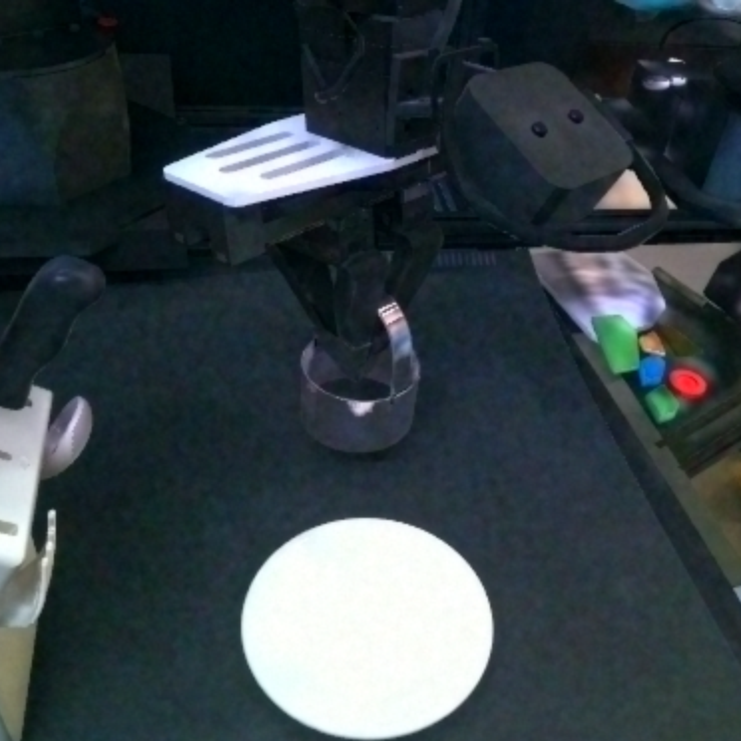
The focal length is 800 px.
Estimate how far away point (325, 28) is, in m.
0.279
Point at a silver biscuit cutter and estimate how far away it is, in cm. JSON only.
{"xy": [371, 421], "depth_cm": 36.5}
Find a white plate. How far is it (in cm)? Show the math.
Location: (373, 640)
Edges: (241, 629), (493, 629)
Apparent span = 493 - 241 = 252 px
True span ≈ 9.8 cm
Distance = focal length * true span / apparent span = 800 * 9.8 / 252 = 31.1 cm
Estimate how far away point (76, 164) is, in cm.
45.2
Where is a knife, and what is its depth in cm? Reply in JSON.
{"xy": [72, 293], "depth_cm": 22.3}
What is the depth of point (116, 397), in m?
0.409
